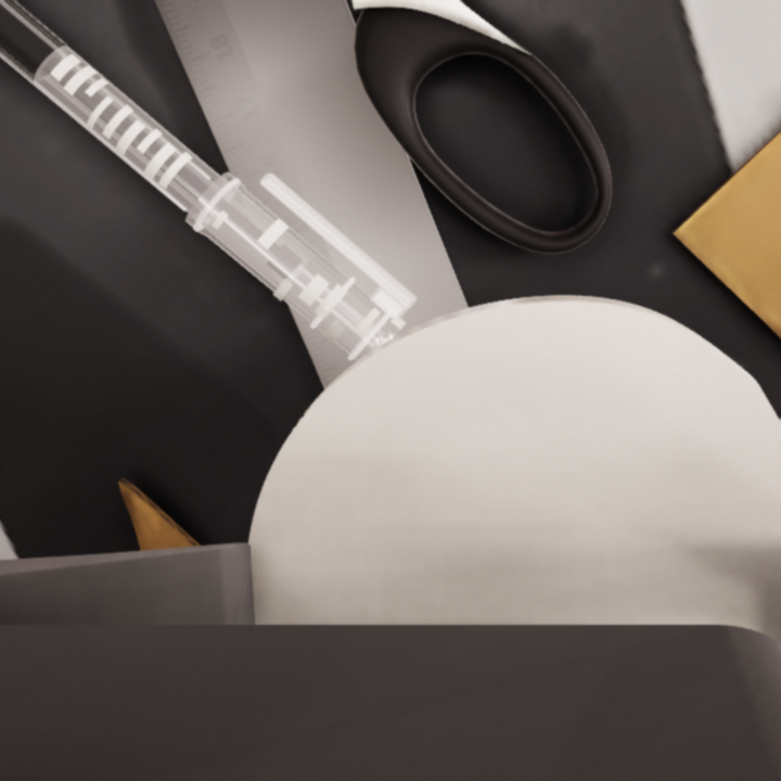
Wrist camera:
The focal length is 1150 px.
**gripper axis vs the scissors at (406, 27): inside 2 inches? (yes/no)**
No.

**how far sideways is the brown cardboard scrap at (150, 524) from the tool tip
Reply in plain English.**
The lateral move that lines the hand up with the brown cardboard scrap at (150, 524) is 2.6 inches to the left.

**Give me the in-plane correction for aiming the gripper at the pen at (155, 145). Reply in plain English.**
Depth aside, aligning with the pen at (155, 145) needs a move of 2.3 inches to the left and 2.0 inches up.

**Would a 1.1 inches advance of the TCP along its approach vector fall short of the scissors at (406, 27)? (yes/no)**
Yes.

